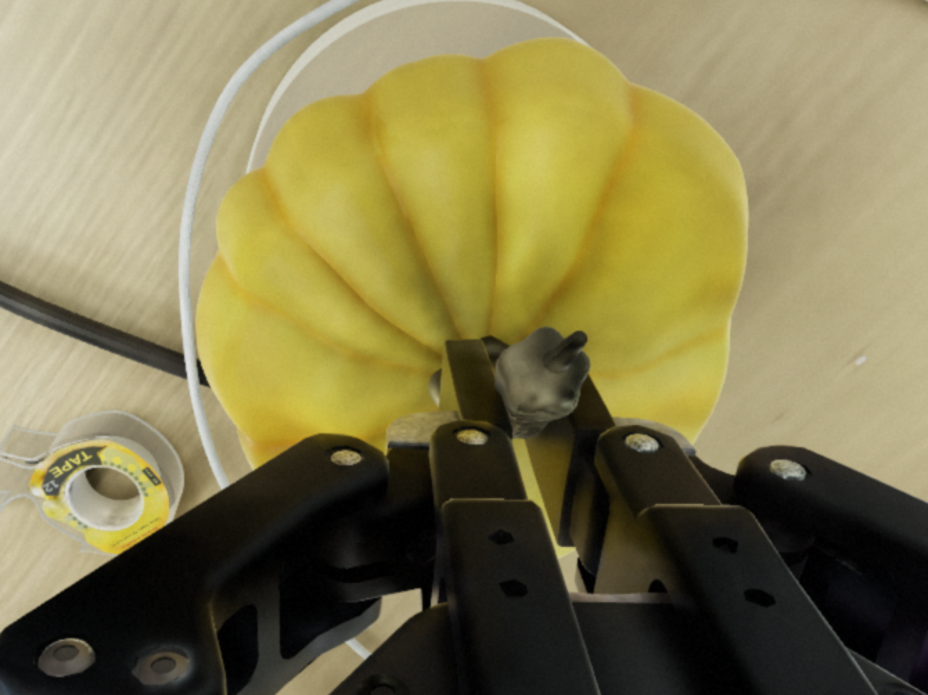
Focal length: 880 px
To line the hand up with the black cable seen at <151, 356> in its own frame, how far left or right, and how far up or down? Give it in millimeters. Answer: Go 100 millimeters left and 51 millimeters down.
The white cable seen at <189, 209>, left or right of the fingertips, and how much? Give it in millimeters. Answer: That's 81 millimeters left.
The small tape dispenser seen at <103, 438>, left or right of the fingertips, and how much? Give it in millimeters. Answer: That's 122 millimeters left.
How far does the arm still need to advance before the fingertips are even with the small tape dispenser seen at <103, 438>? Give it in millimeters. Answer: 126 millimeters in the pointing direction.
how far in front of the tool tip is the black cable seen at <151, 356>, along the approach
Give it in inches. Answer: It's 4.9 inches.
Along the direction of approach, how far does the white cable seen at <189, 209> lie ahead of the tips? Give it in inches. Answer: About 4.6 inches, forward only.
